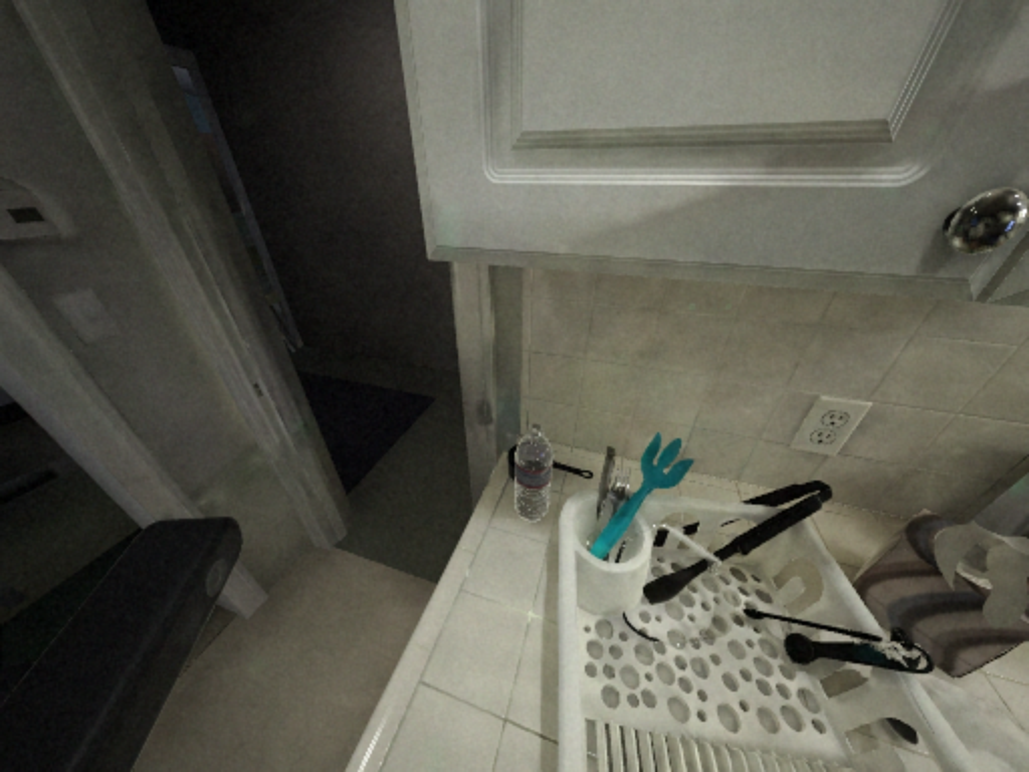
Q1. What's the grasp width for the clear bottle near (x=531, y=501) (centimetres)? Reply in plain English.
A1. 6.0 cm or so.

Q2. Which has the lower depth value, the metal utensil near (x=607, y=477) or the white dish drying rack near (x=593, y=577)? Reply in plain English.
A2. It looks like the white dish drying rack is nearer.

